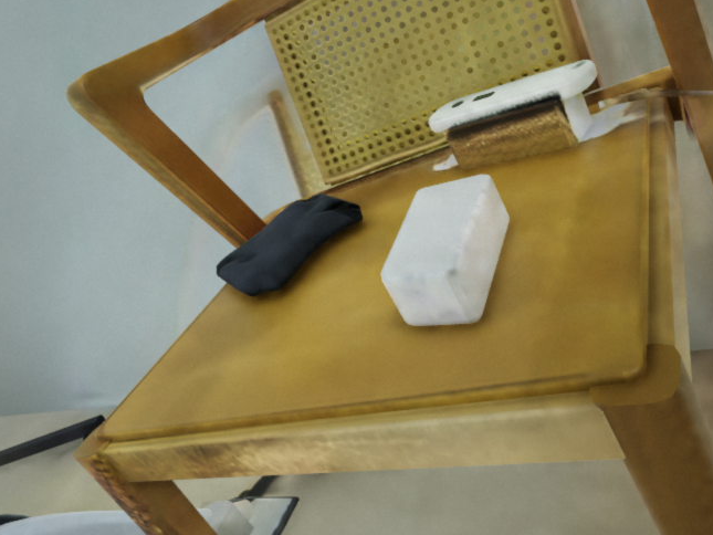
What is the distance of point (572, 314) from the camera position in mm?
356

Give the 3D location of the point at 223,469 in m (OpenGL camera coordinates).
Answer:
(-0.095, -0.144, -0.461)

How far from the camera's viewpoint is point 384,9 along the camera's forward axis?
2.602 ft

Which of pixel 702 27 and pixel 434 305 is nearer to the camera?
pixel 434 305

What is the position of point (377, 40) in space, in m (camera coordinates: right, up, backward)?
(0.024, 0.255, -0.716)

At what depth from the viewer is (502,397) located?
336 mm

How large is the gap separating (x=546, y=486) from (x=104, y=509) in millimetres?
922

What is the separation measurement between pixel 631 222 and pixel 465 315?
0.124 meters

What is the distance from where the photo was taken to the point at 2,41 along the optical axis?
1.111 meters

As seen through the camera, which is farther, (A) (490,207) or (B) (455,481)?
(B) (455,481)

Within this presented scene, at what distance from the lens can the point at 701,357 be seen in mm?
869

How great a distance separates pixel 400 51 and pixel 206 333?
445 millimetres

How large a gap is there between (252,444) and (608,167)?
331mm

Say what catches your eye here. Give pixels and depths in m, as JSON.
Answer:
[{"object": "black cloth", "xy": [251, 276], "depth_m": 0.603}, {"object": "long white rounded bar", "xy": [549, 123], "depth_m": 0.546}, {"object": "white rectangular block", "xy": [440, 227], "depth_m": 0.429}]

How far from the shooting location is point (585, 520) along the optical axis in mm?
750

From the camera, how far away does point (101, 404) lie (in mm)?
1761

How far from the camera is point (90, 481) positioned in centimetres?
143.8

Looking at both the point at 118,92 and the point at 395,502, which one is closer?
the point at 118,92
